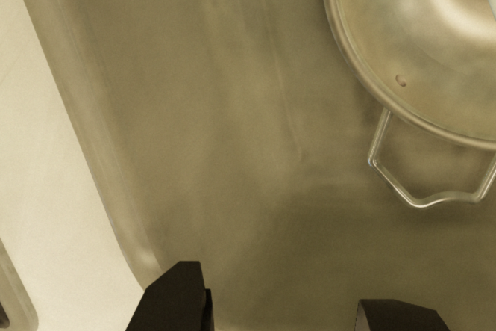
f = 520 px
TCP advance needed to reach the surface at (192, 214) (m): 0.05
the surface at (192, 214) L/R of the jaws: left
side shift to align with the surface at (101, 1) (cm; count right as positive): -4
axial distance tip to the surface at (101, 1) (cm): 5
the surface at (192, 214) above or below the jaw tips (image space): above
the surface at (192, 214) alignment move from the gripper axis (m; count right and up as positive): [-0.03, -0.02]
